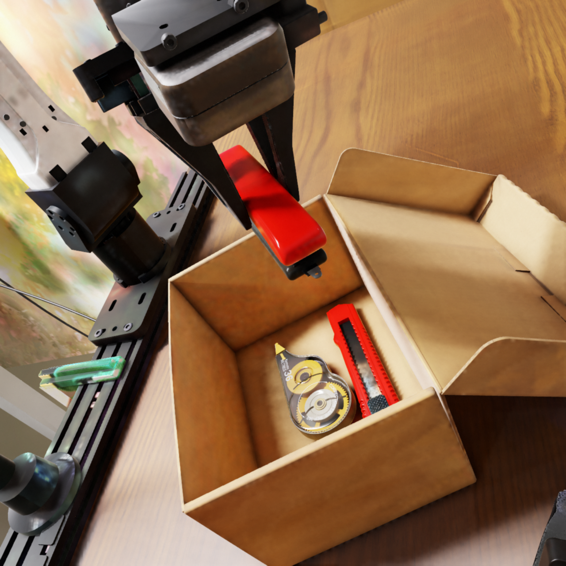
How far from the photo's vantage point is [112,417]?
43.7 centimetres

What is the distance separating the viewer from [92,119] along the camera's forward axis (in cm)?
114.7

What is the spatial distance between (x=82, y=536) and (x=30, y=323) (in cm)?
165.1

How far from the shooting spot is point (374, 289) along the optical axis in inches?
13.20

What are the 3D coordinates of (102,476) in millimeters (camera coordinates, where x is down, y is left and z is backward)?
(159, 149, -415)

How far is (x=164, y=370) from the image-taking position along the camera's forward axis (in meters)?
0.472

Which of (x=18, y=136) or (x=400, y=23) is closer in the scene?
(x=18, y=136)

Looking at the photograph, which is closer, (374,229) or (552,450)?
(552,450)

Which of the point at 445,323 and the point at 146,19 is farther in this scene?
the point at 445,323

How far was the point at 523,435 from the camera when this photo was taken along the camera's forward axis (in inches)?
11.50

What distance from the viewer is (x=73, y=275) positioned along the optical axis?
5.211 ft

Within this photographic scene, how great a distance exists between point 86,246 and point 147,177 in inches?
31.90

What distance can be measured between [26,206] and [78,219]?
3.584 ft

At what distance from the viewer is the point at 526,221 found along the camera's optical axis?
360mm

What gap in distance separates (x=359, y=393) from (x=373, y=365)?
2.3 cm

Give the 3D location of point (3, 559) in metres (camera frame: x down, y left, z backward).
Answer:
(0.211, 0.213, -0.385)

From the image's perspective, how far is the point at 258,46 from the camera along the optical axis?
15.2 cm

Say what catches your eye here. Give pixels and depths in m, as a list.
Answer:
- correction tape dispenser (315,392): 0.358 m
- red stapler (274,207): 0.247 m
- red utility knife (377,389): 0.347 m
